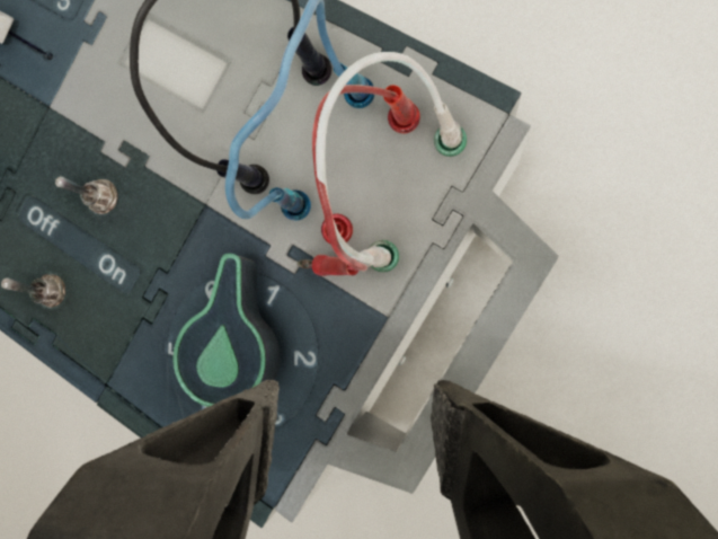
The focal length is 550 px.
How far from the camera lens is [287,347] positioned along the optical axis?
0.25m

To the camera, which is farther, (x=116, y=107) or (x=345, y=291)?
(x=116, y=107)

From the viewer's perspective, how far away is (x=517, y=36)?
31.4cm

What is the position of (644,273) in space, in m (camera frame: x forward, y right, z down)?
(0.297, 0.153, 0.002)

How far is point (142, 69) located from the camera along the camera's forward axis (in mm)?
266

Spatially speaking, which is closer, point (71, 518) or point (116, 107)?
point (71, 518)

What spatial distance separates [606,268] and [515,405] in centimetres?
9.0

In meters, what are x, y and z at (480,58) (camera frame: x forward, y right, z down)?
(0.318, 0.070, -0.121)

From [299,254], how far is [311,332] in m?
0.04

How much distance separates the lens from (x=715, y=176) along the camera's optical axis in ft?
0.95

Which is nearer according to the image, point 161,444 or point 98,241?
point 161,444

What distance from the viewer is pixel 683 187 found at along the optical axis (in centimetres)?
29.4

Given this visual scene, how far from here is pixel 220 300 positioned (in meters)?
0.23

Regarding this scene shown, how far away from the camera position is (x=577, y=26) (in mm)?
307

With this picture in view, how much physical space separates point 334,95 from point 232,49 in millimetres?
125

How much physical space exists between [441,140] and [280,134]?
0.237 feet

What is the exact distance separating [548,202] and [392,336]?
0.438 ft

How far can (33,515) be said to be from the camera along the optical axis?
37.2 cm

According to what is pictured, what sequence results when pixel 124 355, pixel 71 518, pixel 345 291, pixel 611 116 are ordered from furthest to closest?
pixel 611 116
pixel 124 355
pixel 345 291
pixel 71 518

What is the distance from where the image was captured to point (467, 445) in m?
0.12

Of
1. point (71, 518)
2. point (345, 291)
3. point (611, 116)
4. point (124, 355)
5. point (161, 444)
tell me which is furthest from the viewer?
point (611, 116)

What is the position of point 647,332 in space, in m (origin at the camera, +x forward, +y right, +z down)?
(0.296, 0.155, 0.034)

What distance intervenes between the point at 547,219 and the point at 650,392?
108 mm
